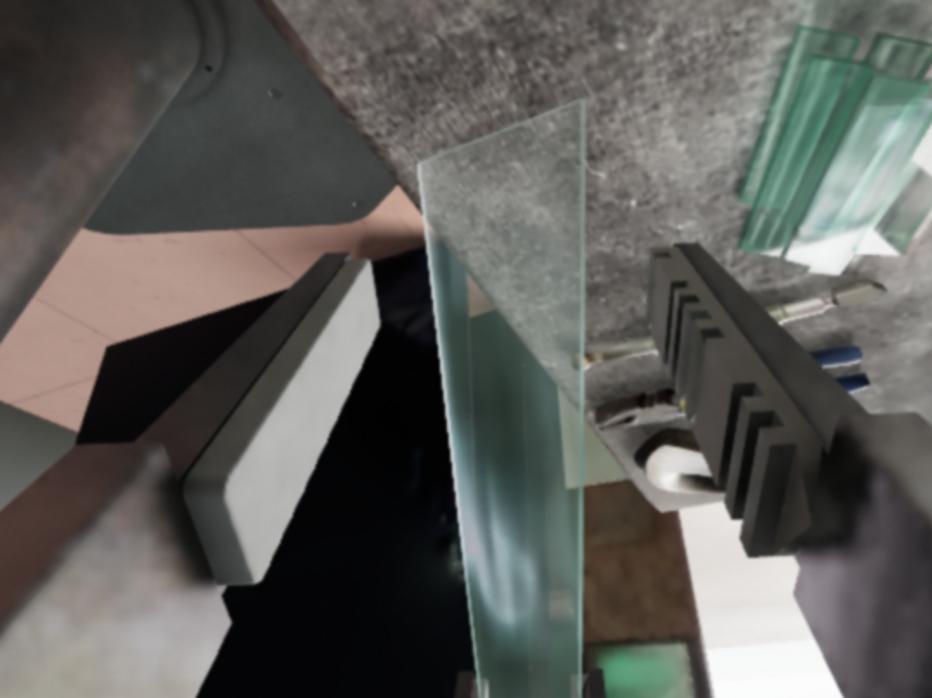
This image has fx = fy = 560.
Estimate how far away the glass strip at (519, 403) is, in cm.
10.1
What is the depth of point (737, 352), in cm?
5.4
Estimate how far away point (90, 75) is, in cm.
38.8
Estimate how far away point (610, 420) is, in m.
0.409
